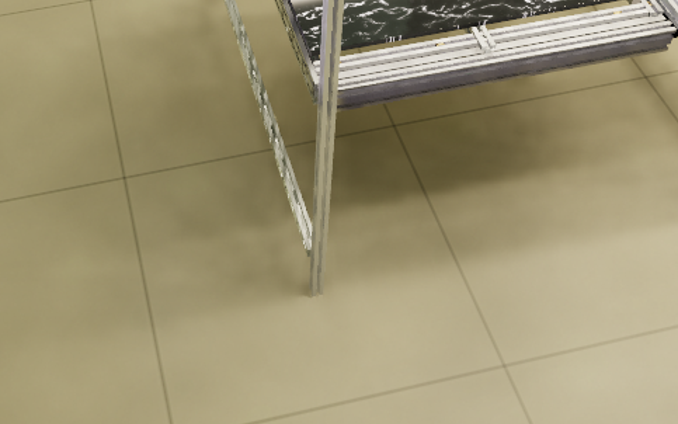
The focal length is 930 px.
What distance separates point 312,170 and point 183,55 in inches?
24.37

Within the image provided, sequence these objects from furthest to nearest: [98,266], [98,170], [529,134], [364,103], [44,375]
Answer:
1. [529,134]
2. [98,170]
3. [98,266]
4. [44,375]
5. [364,103]

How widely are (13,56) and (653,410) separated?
2077 millimetres

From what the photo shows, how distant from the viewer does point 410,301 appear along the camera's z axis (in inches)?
94.24

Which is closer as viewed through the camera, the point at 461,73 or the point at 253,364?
the point at 461,73

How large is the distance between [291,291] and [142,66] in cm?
94.3

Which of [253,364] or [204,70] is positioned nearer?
[253,364]

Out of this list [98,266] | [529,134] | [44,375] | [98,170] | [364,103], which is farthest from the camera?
[529,134]

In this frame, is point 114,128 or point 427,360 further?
point 114,128

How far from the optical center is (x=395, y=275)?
243.7 cm

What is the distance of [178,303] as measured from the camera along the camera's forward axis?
2.347 metres

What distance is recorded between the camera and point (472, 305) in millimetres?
2397

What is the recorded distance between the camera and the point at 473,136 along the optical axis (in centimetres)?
274.3

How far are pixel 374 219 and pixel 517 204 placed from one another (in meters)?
0.394

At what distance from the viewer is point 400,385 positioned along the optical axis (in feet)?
7.388

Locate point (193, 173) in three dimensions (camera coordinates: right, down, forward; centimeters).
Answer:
(-41.4, -10.9, 260.5)

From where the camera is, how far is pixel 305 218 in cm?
233.2

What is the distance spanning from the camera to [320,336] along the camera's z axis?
91.22 inches

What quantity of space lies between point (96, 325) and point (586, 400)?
3.878 feet

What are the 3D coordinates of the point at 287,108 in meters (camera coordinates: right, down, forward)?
(-0.157, -0.309, 2.775)

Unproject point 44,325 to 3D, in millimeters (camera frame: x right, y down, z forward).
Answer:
(-738, 284, 2286)

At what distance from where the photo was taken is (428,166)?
266.6cm

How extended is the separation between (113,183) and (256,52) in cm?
66.4
